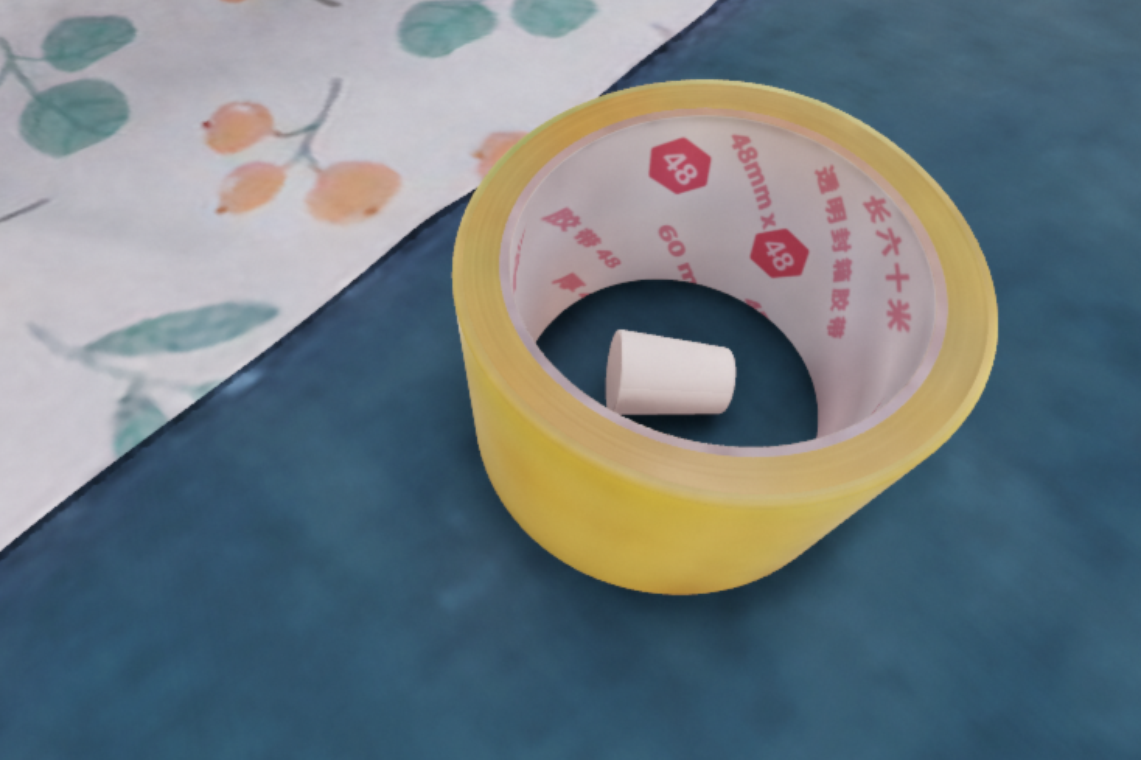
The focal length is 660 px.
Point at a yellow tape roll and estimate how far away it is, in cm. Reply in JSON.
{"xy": [806, 210], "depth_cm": 14.6}
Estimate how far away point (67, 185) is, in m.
0.197
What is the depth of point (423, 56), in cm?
22.7
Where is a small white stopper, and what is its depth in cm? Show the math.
Position in the image: (697, 376)
Edge pixels: (606, 372), (735, 372)
Size in the image = 735 - 606 = 129 px
Actual size: about 3.1 cm
Depth = focal length * actual size / size in the image = 660 * 3.1 / 129 = 15.9 cm
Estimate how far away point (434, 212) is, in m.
0.193
